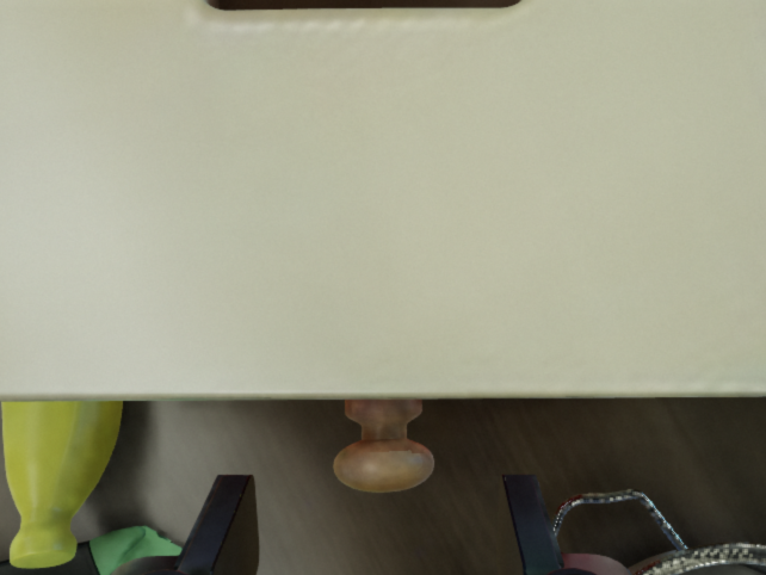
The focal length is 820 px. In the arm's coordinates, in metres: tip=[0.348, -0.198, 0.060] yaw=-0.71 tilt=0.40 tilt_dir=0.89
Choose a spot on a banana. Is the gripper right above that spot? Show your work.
Banana: pixel (44, 482)
Spot straight below the gripper: (390, 482)
Gap right in the picture ≈ -0.089 m
Gap up in the picture ≈ 0.002 m
Picture right, in the arm's axes = (cos(yaw), sin(yaw)) = (cos(-0.71), sin(-0.71)) = (0.758, -0.652)
Picture up, in the arm's axes = (-sin(yaw), cos(yaw)) = (0.652, 0.758)
Move = gap right × picture right + gap up × picture up = -0.089 × (0.758, -0.652) + 0.002 × (0.652, 0.758) = (-0.066, 0.060) m
Target = tip + move = (0.348, -0.198) + (-0.066, 0.060) = (0.282, -0.138) m
Distance to move = √((-0.066)² + 0.060²) = 0.089 m
Lined up (within 0.02 m)? 0.089 ≥ 0.02, so no
